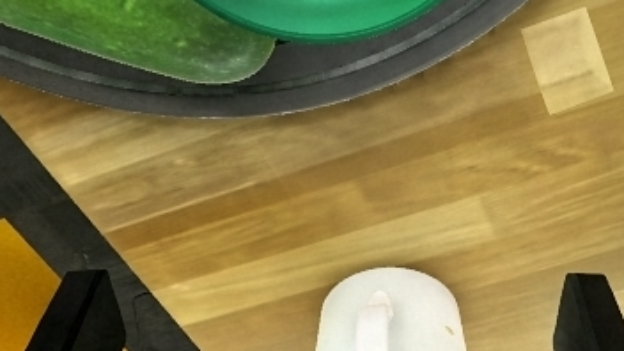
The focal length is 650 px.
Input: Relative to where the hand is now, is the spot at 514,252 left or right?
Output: Right.
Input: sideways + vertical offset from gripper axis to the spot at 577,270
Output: 9.9 cm to the right, 12.1 cm down.
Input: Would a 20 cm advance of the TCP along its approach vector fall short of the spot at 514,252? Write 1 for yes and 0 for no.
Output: 0
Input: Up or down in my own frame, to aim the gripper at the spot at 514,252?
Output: Down.
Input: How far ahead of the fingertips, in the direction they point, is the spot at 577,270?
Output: 10.9 cm.
